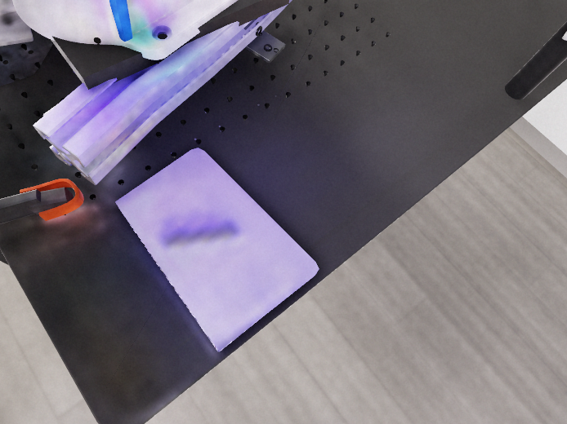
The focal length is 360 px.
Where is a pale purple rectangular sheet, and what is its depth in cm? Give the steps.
Pixel: (192, 231)
Endpoints: (168, 165), (269, 311)
Size in the image = √((269 − 168)² + (311 − 165)²) = 178 px
Real size ≈ 15.5 cm
Depth = focal length × real size / size in the image = 360 × 15.5 / 178 = 31.3 cm
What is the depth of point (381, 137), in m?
0.365
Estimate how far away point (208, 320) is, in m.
0.270
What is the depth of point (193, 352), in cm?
27.2
